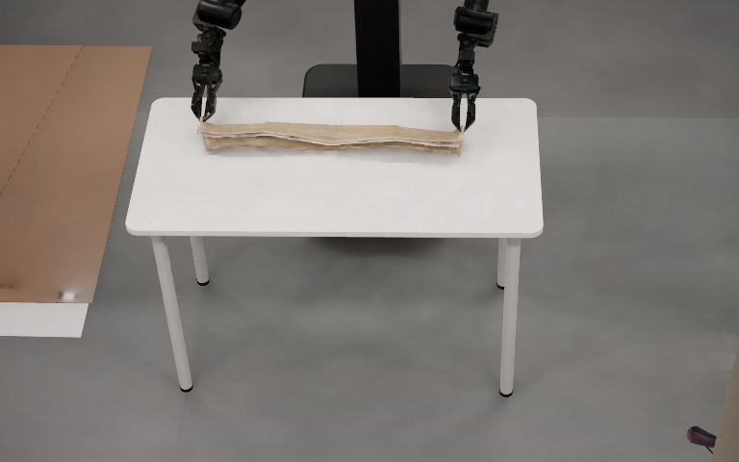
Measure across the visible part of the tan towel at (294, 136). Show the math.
Physical span: about 80.1 cm
Endpoints: (196, 133), (462, 142)
Span in pixels = sqrt((462 - 196)^2 + (142 - 133)^2) = 266 px
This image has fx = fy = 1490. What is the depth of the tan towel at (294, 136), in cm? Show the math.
Distance from the camera = focal length * physical span / span in pixels = 1490 * 80.1 / 266 = 448.7 cm
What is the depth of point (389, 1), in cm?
494.4
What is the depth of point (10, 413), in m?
4.835
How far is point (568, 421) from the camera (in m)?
4.752
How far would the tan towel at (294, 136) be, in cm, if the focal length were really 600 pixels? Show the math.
Distance from the camera = focal length * physical span / span in pixels = 600 * 80.1 / 266 = 180.7 cm
